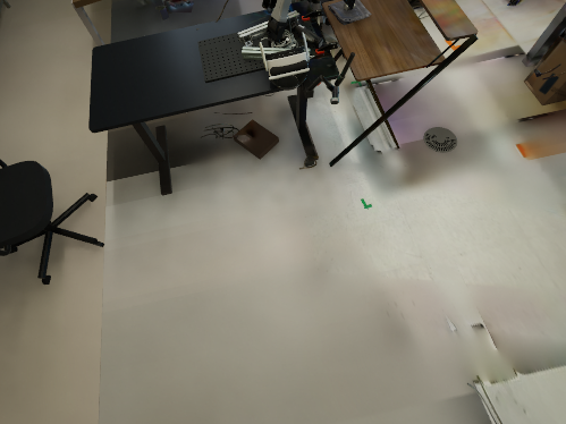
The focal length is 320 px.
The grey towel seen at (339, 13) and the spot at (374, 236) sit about 127 centimeters from each other.
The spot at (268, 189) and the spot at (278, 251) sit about 43 centimeters from each other.
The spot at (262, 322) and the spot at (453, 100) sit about 206 centimeters from each other.
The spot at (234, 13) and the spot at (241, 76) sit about 186 centimeters from each other.
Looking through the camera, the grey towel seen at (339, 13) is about 174 centimeters away.
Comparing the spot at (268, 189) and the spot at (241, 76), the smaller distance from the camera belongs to the spot at (241, 76).
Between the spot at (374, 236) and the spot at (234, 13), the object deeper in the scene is the spot at (234, 13).
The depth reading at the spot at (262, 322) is 177 centimeters.
